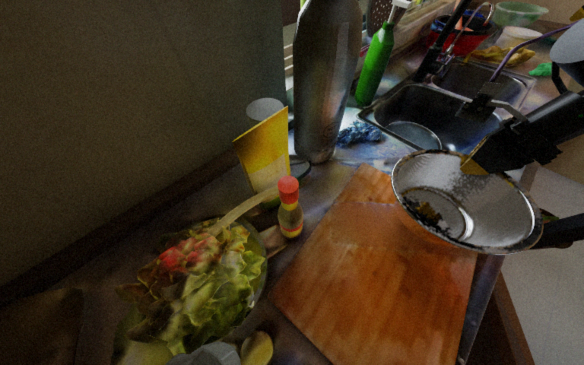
Now determine: the red container at <465, 43> or the metallic flask at <319, 51>, which is farther from the camera?
red container
What is the depth value of the silver metal bowl at <489, 214> in mm?
295
Between the black faucet at <421, 72> and the surface at <319, 1>, which is further from where the shot was taken?
black faucet at <421, 72>
When you look at this photo, can you tell me which of the two, the yellow white container at <264, 143> or the surface at <522, 84>, is positioned farther away from the camera that took it?
surface at <522, 84>
Where along the depth axis is the salad container at <211, 252>, counting from the camera in mm?
246
Could you estimate how far the surface at <84, 77> is from the camera in mm?
235
Between the surface at <1, 105> and the surface at <487, 97>, which is further from where the shot was taken?
surface at <487, 97>
Find the distance between the surface at <532, 226> and the camera. Report lengths in mm.
232
